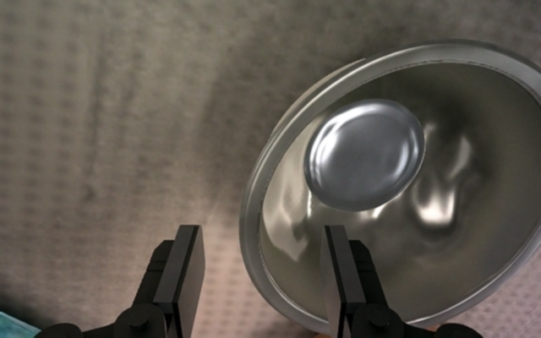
> How far from the tips of my gripper is the point at [214, 188]? [cm] Answer in JSON.
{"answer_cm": 7.0}
> how should the end effector move to reach the point at [34, 178], relative to itself
[cm] Answer in JSON. Positive means right and up and forward.
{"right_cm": -10.3, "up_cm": 0.0, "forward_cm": 5.2}
> What is the full left/right, up/down, forward/back move of the jaws toward the point at [254, 82]? [cm] Answer in JSON. Count right and up and forward as positive.
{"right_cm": -0.4, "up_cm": 4.0, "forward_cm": 6.8}
